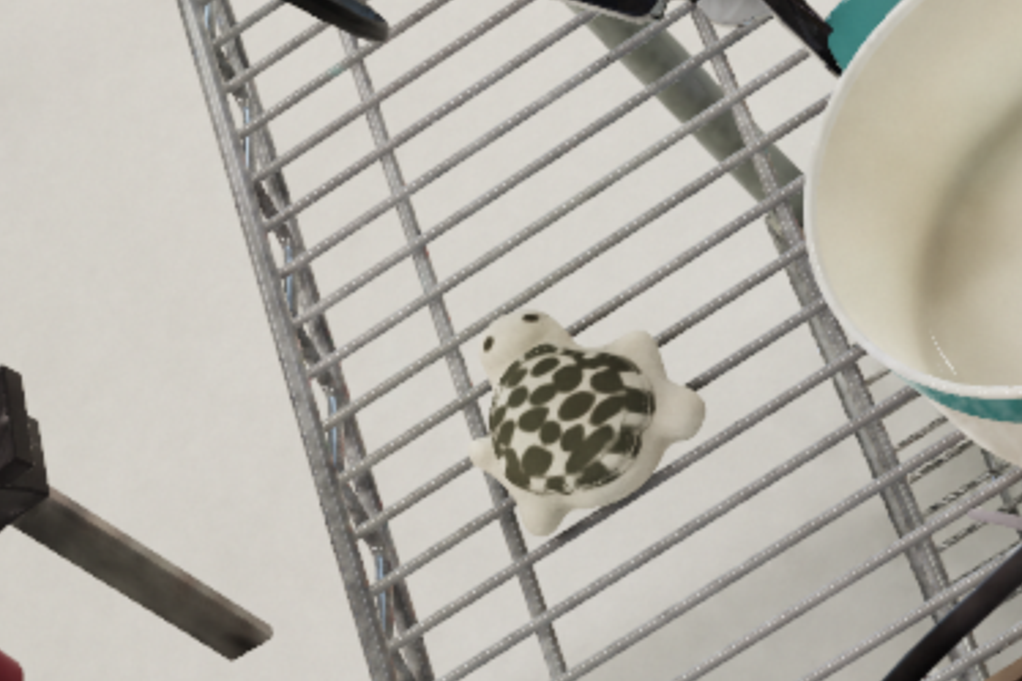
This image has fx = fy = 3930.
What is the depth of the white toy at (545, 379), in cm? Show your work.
Physical span: about 6.0 cm
Endpoints: (497, 320), (635, 489)
Span in pixels = sqrt((635 - 497)^2 + (489 - 320)^2) = 218 px
Depth = focal length * physical span / span in pixels = 3930 * 6.0 / 218 = 108.2 cm
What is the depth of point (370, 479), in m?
1.117
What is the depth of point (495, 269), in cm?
211.1
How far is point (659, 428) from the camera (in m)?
1.032
